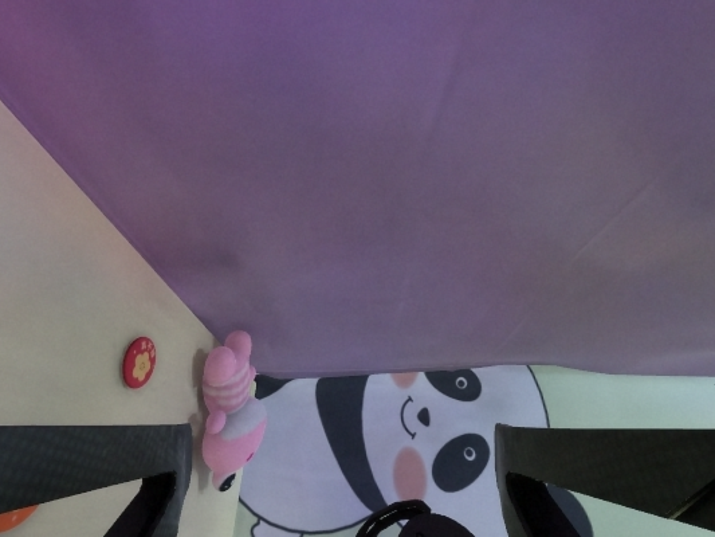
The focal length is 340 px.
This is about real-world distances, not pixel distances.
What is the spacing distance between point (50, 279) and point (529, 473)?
1.018 ft

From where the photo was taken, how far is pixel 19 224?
219mm

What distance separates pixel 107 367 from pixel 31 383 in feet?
0.24

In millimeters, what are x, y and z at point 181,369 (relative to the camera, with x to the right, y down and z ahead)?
(-225, 129, 434)

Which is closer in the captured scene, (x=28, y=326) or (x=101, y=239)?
(x=28, y=326)

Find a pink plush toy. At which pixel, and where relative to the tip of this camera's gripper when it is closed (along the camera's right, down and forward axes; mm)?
(228, 403), offset (-181, 148, 406)

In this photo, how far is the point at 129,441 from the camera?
59 millimetres

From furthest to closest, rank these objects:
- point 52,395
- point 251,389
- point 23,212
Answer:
point 251,389 → point 52,395 → point 23,212

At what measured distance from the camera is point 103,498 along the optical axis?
0.979 ft

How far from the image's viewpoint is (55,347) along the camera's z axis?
24.8cm

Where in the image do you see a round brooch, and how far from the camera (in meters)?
(141, 347), 0.338 meters

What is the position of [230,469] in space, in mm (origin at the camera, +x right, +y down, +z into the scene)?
(-181, 283, 482)

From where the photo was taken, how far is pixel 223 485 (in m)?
0.48

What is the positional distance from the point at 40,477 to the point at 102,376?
319mm

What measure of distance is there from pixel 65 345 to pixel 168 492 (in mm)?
257

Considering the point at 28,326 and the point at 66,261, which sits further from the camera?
the point at 66,261

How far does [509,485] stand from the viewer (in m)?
0.07

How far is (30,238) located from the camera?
0.23 metres

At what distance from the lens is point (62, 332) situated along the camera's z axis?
0.25 m
